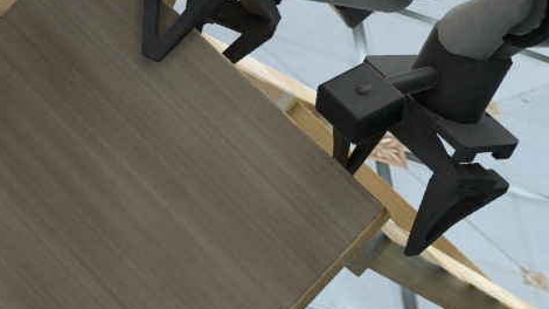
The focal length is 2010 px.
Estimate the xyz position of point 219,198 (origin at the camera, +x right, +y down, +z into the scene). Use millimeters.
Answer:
(-36, 29, 1313)

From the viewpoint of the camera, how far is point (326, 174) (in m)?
1.29

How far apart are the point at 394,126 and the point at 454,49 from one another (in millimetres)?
68

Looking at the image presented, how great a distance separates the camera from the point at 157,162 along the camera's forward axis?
1335 millimetres

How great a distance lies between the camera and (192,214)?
1316 mm

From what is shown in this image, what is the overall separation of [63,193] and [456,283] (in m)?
0.30

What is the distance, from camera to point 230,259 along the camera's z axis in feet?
4.26

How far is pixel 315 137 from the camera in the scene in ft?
5.61

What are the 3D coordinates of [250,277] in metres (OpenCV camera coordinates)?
(-0.015, 0.079, 1.290)

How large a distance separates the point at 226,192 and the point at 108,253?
9.0 cm

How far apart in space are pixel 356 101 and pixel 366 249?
0.376ft

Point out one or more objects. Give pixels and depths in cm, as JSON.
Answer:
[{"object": "tall stool", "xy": [193, 198], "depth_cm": 131.9}]

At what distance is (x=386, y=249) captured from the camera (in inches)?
53.47

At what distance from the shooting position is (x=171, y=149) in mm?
1334

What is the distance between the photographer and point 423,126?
1308mm
